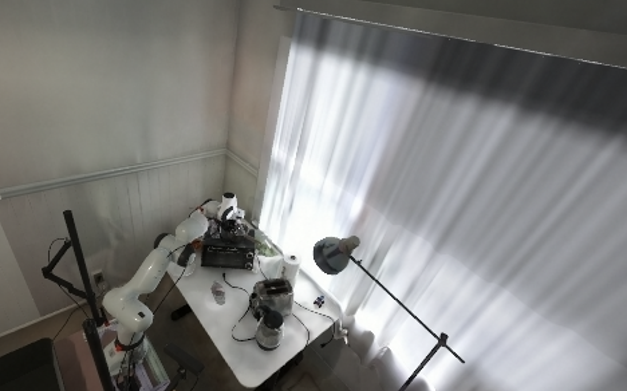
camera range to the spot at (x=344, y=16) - 1.5 m
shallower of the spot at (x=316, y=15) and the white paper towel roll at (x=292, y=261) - the spot at (x=316, y=15)
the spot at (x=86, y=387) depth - 1.2 m
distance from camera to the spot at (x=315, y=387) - 2.2 m
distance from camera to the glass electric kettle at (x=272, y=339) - 1.5 m
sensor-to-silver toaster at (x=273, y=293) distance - 1.8 m
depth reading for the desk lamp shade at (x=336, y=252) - 1.5 m
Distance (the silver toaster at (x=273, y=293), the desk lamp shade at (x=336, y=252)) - 0.5 m
